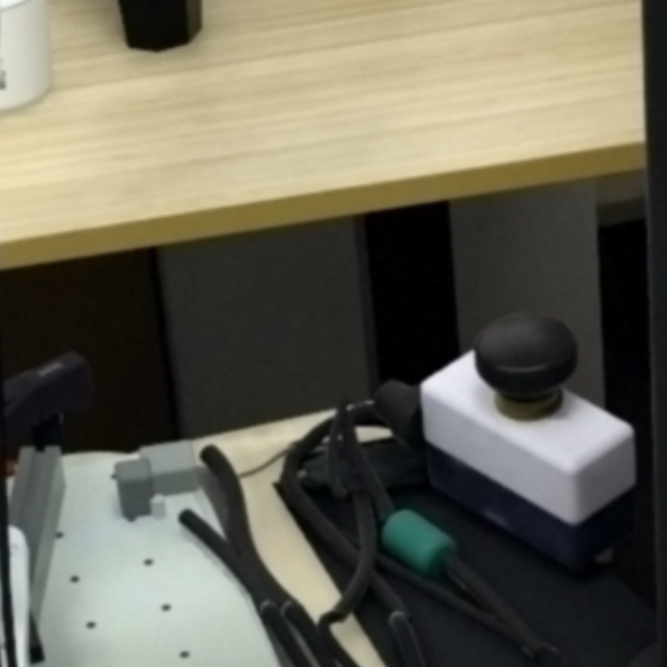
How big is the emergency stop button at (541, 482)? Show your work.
True size ≈ 13.1 cm
Edges: (463, 356), (589, 560)
Size in the image = √((589 - 463)² + (560 - 356)²) = 240 px
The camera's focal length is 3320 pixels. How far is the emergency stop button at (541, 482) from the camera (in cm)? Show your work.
Depth = focal length · true size / size in the image = 3320 · 13.1 / 240 = 181.2 cm
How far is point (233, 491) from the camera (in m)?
1.81
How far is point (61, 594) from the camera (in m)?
1.78
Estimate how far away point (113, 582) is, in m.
1.78
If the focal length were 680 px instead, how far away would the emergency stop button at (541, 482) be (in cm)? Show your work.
Depth = focal length · true size / size in the image = 680 · 13.1 / 240 = 37.1 cm
